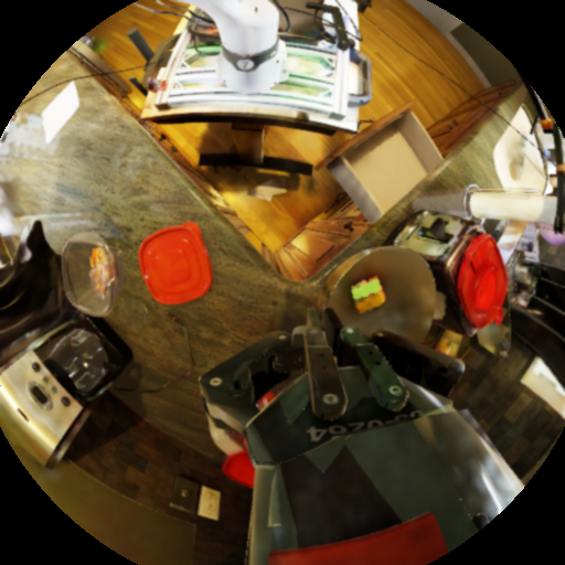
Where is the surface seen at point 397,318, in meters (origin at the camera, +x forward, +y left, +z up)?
(0.208, -0.122, -0.038)

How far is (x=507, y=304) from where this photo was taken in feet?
1.136

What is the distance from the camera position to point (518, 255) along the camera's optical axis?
1.535 ft

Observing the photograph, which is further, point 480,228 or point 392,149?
point 392,149

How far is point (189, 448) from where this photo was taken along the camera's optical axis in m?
0.565

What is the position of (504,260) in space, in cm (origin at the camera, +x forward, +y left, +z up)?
(36.1, -58.8, 5.7)

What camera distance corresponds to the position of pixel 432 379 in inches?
3.09

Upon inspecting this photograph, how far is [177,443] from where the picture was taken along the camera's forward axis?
1.794 feet

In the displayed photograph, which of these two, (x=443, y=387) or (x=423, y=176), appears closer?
(x=443, y=387)

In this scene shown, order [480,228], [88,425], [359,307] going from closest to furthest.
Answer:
[359,307] < [480,228] < [88,425]

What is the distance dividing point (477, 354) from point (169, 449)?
1.115 m

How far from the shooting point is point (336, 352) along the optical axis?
0.133 metres

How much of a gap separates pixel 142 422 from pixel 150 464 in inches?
5.80

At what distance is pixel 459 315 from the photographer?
29.7 centimetres

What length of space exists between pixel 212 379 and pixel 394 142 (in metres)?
0.777

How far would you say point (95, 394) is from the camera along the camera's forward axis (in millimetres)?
283

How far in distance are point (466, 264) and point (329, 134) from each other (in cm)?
51.7
